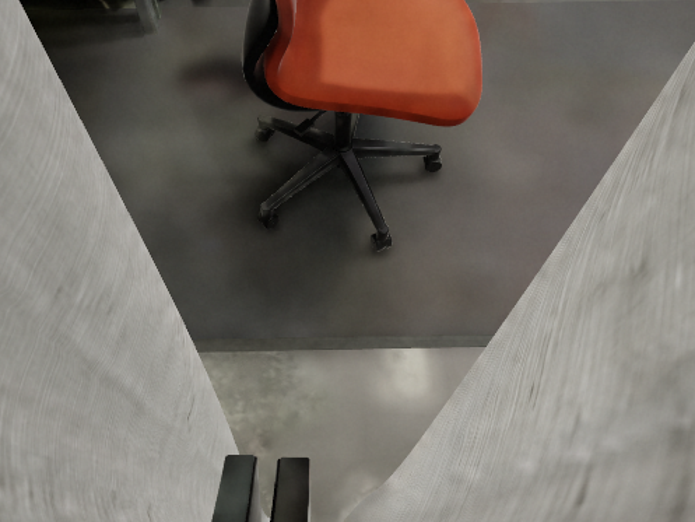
Question: i need the depth for the office chair at (323, 23)
Round it.
Answer: 1.3 metres

Question: How far away does the spot at pixel (466, 350) sit from the point where this was shot? Round it.
Answer: 1.5 metres

Question: Compute the depth of the spot at pixel (298, 146) in camera coordinates. Round it.
Answer: 1.8 metres

Question: Estimate the distance between the camera and the spot at pixel (284, 143). Round it.
Answer: 1.8 metres

Question: Judging from the image, how far is the office chair at (323, 23) from the spot at pixel (284, 143)? Round it.
Answer: 0.6 metres

Question: Does the spot at pixel (332, 49) lie farther from the camera than the spot at pixel (28, 93)? Answer yes or no.
Answer: yes

Question: How far is the spot at pixel (298, 146) located from the spot at pixel (466, 350)? Round it.
Answer: 0.9 metres

Question: More than 1 metre between the camera and the spot at pixel (245, 202)? Answer yes or no.
Answer: yes

